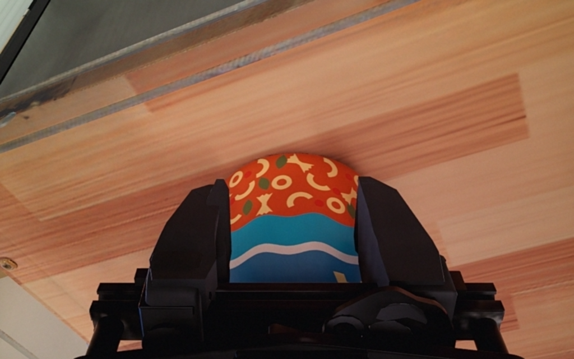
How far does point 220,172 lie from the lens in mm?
223

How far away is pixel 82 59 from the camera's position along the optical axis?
0.846 feet

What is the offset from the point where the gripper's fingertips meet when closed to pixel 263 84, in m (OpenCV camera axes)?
(-0.011, -0.041, 0.010)

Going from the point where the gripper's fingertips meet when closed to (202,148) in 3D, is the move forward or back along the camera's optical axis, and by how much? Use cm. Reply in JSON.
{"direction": "forward", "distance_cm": 2.8}

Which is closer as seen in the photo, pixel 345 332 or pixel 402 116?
pixel 345 332

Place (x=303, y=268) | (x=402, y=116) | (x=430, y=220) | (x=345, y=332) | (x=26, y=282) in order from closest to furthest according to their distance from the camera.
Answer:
(x=345, y=332), (x=303, y=268), (x=402, y=116), (x=430, y=220), (x=26, y=282)

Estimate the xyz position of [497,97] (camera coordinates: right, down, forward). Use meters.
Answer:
(0.069, -0.027, 0.199)

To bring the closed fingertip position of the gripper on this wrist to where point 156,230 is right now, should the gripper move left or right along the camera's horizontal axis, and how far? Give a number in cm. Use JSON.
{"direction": "left", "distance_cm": 5.5}

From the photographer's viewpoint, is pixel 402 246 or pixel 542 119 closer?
pixel 402 246

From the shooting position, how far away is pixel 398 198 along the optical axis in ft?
0.552

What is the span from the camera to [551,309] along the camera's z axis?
0.281m

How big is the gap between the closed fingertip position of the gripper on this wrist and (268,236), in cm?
1.2

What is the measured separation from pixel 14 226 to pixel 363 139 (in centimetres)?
14.2

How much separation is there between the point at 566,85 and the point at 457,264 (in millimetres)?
93

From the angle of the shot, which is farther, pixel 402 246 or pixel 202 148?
pixel 202 148

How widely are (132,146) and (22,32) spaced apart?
5.70 inches

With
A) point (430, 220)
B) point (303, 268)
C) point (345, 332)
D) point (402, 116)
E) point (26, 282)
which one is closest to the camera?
point (345, 332)

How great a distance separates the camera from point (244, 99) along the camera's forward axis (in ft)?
0.657

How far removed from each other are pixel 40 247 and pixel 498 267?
19.2cm

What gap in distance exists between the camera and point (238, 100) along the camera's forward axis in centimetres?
20.0

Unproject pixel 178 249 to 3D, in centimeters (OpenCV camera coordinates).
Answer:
(-2.6, 1.7, 14.9)

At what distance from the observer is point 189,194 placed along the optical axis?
0.173 m

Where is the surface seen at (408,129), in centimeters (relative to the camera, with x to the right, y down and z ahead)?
(4.2, -1.7, 20.9)

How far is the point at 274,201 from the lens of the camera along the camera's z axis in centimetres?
19.9

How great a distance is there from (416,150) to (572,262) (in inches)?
3.83

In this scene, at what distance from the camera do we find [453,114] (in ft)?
0.669

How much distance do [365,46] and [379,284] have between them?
2.99 inches
